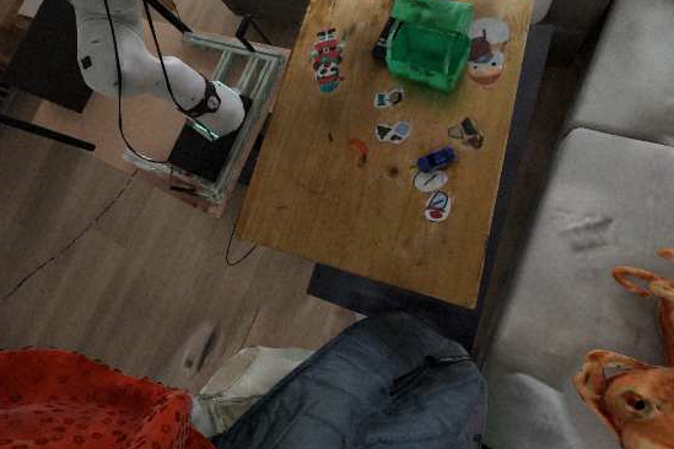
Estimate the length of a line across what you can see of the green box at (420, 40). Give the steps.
True size ≈ 14.3 cm
Edges: (389, 35), (469, 50)
Apparent size = √((469 − 389)² + (50 − 35)²) = 81 px
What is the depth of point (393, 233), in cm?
53.6
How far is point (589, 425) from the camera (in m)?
0.792
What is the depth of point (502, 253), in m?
1.326
